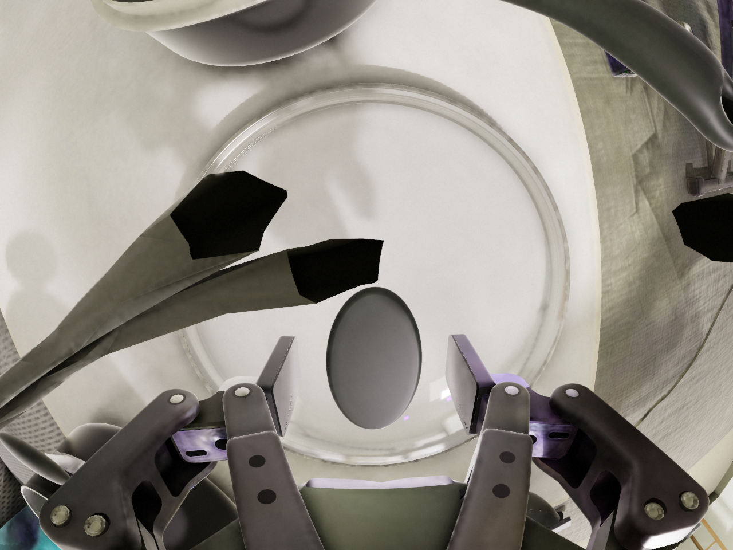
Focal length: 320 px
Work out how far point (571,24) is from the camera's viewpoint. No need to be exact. 7 cm
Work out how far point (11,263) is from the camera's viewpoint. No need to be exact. 16 cm
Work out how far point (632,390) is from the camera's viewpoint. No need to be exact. 74 cm
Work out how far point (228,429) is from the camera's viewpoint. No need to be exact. 6 cm
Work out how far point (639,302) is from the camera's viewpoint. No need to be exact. 66 cm
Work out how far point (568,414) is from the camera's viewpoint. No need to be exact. 7 cm
